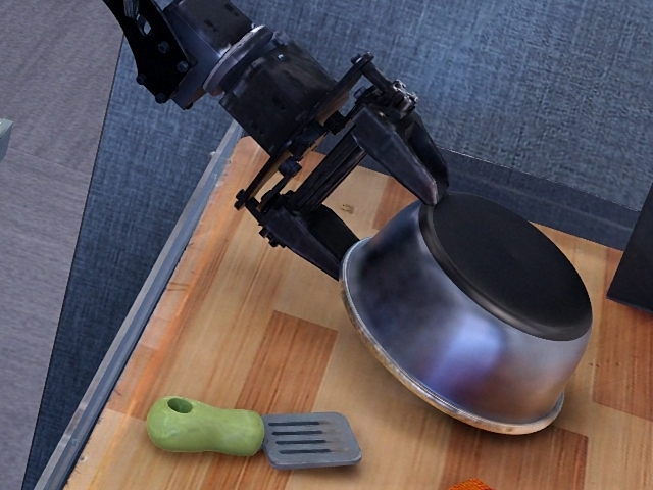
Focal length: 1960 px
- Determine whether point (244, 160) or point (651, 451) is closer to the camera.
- point (651, 451)
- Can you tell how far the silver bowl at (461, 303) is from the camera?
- 82.0 cm
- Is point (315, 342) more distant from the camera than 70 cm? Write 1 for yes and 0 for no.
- 1
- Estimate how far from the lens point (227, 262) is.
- 91.8 cm
